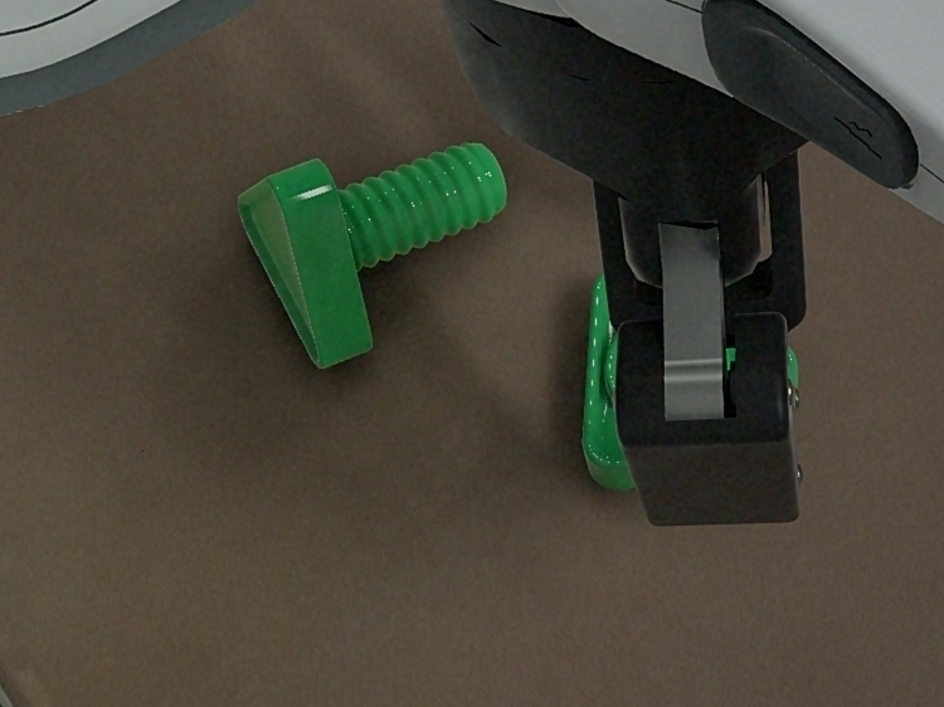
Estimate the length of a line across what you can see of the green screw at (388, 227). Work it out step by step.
Real span ≈ 6.1 cm
Edges: (273, 285), (502, 171)
Span in the image = √((502 − 273)² + (285 − 171)²) = 256 px
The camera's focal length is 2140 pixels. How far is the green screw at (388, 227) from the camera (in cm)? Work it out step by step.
Depth = focal length × real span / span in the image = 2140 × 6.1 / 256 = 51.0 cm
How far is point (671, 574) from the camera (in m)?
0.471
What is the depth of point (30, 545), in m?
0.508
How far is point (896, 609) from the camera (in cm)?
45.7
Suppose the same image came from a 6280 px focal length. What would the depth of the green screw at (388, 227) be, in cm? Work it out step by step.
Depth = focal length × real span / span in the image = 6280 × 6.1 / 256 = 149.6 cm
